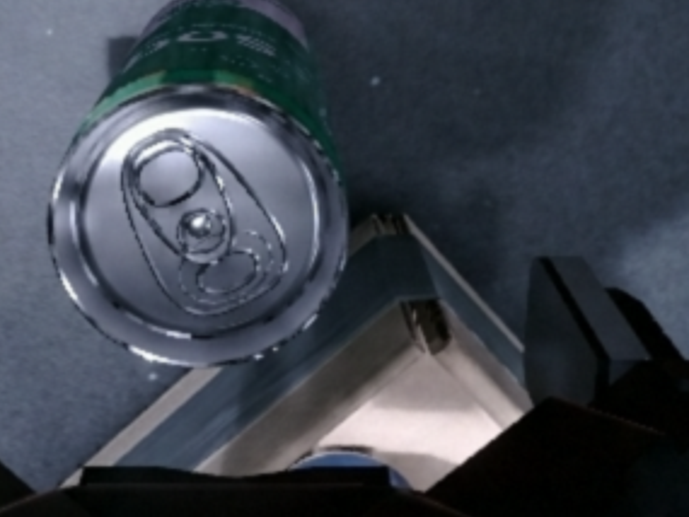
Estimate depth: the green can located at (218,83).
A: 0.336 m
B: 0.187 m
=> B
Can you see whether pixel (549,163) or pixel (303,252) is farther from the camera?
A: pixel (549,163)
B: pixel (303,252)
=> A
Need to know how much deeper pixel (414,465) is than pixel (216,97).
A: 0.935 m
B: 0.526 m
C: 0.296 m
D: 0.166 m
=> D
